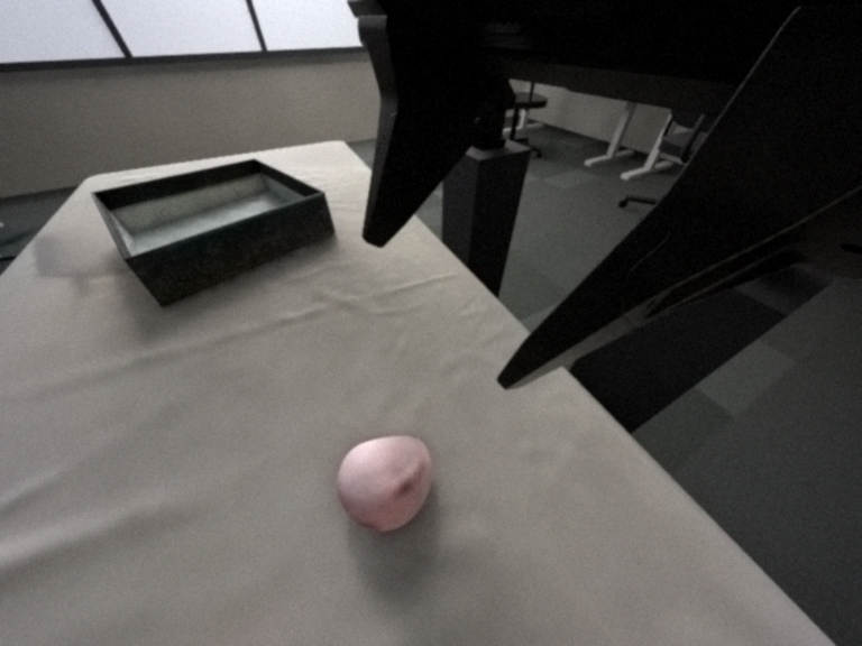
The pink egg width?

Somewhere near 0.064 m.

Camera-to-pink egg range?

0.174 m or so.

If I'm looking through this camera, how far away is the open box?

The open box sits about 0.483 m away.

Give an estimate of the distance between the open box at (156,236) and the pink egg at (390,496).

Close to 0.603 m.

